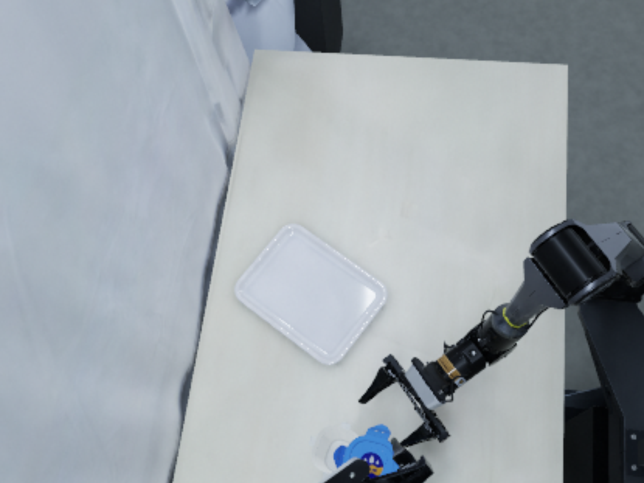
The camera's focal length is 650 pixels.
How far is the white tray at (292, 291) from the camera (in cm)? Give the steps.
True span ≈ 25.6 cm
Edges: (260, 253), (362, 331)
Span in pixels = √((362 - 260)² + (331 - 253)²) = 128 px
Depth = focal length · true span / span in pixels = 650 · 25.6 / 128 = 130.0 cm
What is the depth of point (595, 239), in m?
0.82
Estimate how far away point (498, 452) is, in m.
1.15
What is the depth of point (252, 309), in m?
1.26
